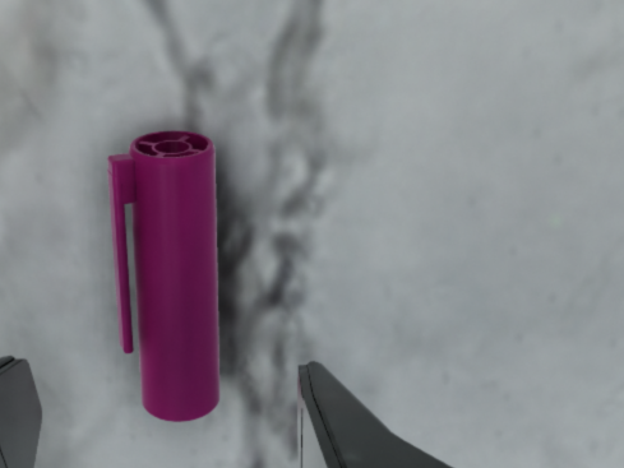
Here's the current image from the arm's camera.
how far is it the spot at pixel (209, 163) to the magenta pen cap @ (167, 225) 0.011 metres
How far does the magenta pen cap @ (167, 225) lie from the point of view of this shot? 0.131 metres
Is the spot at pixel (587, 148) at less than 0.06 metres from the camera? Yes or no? No
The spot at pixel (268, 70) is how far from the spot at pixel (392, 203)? 0.028 metres
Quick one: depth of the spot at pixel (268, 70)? 0.135 metres
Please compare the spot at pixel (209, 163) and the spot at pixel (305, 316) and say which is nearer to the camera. The spot at pixel (209, 163)
